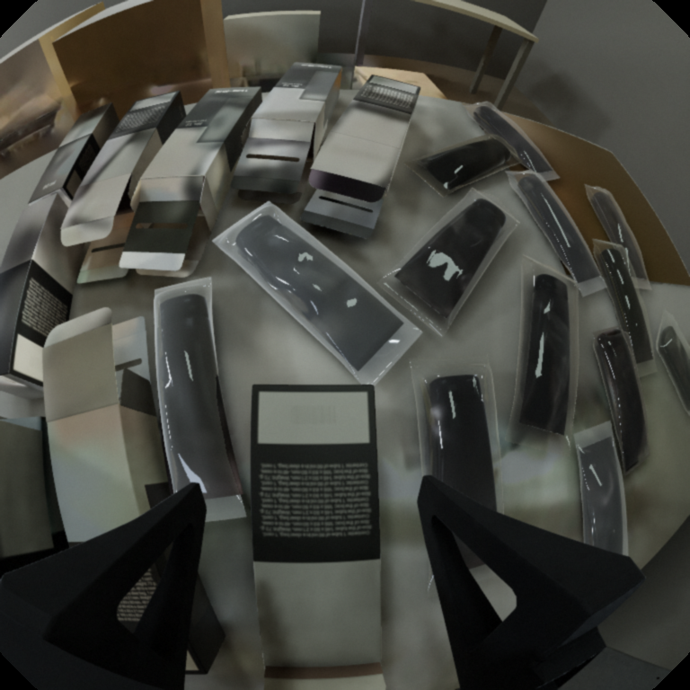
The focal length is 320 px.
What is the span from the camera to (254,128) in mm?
241

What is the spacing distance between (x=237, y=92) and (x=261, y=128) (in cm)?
8.4

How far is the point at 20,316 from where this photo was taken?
14.0 centimetres

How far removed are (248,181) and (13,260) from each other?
0.720 feet

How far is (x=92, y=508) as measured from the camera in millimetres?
121

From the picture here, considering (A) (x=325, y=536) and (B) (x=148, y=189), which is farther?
(B) (x=148, y=189)

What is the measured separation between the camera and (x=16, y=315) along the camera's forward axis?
13.7 centimetres

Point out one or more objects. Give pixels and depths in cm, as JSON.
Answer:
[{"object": "bagged tube", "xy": [451, 248], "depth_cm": 23.4}, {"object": "open box", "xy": [369, 125], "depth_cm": 24.3}]

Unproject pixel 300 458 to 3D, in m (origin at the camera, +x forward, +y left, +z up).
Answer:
(0.147, 0.022, -0.055)

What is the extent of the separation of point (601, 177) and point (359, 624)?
2.202ft

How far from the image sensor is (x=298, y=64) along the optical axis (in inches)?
11.43

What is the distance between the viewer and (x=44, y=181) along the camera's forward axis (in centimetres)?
18.1

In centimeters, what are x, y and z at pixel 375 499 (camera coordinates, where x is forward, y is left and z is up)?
(14.3, -1.5, -7.6)

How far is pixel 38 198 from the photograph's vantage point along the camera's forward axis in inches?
6.81

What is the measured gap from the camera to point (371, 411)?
0.158m

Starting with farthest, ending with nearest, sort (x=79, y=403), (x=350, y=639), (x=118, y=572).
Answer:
1. (x=79, y=403)
2. (x=350, y=639)
3. (x=118, y=572)

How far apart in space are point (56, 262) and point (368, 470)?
0.954 ft

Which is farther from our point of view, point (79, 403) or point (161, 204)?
point (161, 204)
